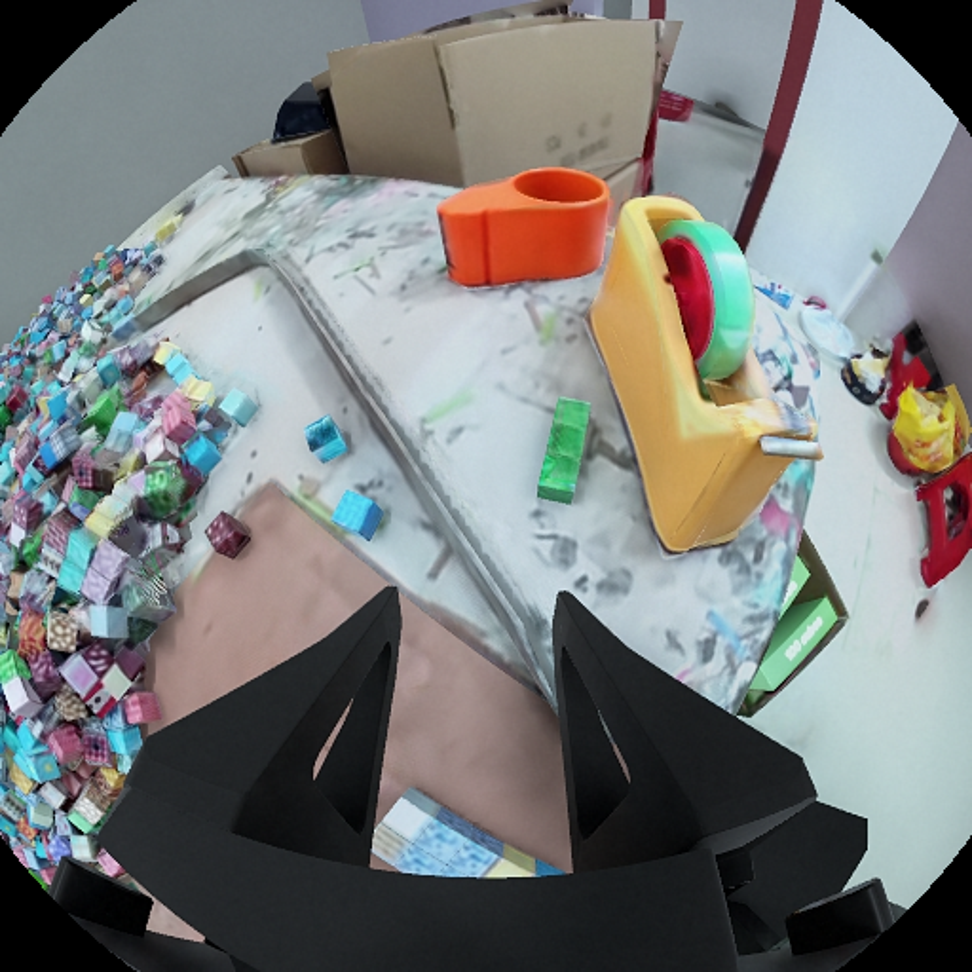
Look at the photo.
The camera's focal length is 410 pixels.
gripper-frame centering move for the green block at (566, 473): 4.6 centimeters right, then 1.8 centimeters down
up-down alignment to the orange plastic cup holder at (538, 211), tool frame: 14.1 centimeters up
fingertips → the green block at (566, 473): 13.0 centimeters
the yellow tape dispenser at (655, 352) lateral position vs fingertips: 9.3 centimeters right
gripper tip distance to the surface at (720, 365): 16.4 centimeters
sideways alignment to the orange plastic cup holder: 4.0 centimeters right
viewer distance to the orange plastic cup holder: 25.7 centimeters
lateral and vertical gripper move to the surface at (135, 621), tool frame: 23.5 centimeters left, then 9.4 centimeters down
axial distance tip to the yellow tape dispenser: 13.1 centimeters
